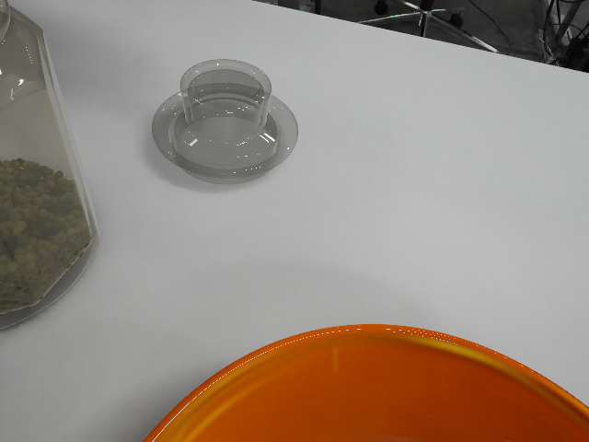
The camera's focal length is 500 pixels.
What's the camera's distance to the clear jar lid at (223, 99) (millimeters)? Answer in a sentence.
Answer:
The z-distance from the camera to the clear jar lid at (223, 99) is 306 mm.
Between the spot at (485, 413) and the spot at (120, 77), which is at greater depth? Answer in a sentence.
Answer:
Of the spot at (485, 413) and the spot at (120, 77), the more remote from the camera is the spot at (120, 77).
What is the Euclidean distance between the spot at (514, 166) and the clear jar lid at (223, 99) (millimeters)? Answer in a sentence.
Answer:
The distance from the spot at (514, 166) to the clear jar lid at (223, 99) is 225 mm.
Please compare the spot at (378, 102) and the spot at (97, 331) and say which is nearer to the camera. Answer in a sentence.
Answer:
Comparing the spot at (378, 102) with the spot at (97, 331), the nearer to the camera is the spot at (97, 331).
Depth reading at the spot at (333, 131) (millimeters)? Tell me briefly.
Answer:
The depth at the spot at (333, 131) is 384 mm.
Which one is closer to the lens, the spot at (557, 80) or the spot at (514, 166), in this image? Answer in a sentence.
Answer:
In this photo, of the spot at (557, 80) and the spot at (514, 166), the one closer to the camera is the spot at (514, 166).
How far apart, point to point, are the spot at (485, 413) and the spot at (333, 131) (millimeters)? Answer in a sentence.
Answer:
The distance from the spot at (485, 413) to the spot at (333, 131) is 240 mm.
